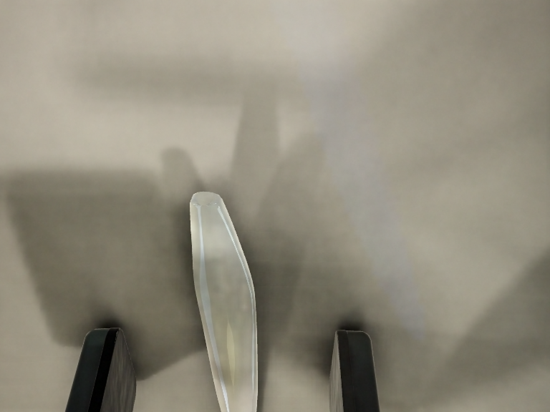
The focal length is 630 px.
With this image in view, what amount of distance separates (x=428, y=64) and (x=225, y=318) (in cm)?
5.0

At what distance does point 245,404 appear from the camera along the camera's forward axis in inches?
4.92

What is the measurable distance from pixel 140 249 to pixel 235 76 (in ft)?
0.124

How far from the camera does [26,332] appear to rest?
4.87 inches

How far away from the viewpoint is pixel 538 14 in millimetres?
79

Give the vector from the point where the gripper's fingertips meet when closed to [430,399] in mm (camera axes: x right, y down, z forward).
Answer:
(43, 12, 9)

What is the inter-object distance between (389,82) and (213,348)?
2.20 inches

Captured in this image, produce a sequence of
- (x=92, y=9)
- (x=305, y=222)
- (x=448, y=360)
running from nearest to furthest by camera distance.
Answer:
(x=92, y=9)
(x=305, y=222)
(x=448, y=360)

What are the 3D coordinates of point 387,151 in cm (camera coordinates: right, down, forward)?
(1.7, -0.8, 9.4)

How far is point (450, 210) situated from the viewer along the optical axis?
10.1 cm

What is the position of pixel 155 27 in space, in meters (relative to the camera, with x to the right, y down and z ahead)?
(-0.016, -0.023, 0.082)

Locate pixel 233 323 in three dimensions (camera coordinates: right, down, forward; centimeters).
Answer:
(-0.7, 1.9, 10.4)

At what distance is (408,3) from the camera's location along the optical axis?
79mm

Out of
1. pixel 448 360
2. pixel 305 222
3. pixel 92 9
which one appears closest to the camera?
pixel 92 9

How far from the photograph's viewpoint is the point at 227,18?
3.17 inches

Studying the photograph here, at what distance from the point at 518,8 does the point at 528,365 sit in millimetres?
77

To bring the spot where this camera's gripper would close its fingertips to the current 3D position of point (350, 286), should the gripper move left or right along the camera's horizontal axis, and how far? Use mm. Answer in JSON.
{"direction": "right", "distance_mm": 23}

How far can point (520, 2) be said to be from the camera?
78mm

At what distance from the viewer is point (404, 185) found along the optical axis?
0.098 m

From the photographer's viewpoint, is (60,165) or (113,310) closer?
(60,165)

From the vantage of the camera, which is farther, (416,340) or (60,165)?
(416,340)

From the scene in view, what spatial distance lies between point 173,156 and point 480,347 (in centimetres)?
7.2

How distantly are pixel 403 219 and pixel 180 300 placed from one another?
44 millimetres

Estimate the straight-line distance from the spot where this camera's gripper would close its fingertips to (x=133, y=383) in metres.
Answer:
0.021

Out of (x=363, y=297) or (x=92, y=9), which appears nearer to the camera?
(x=92, y=9)

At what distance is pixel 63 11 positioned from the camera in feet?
0.264
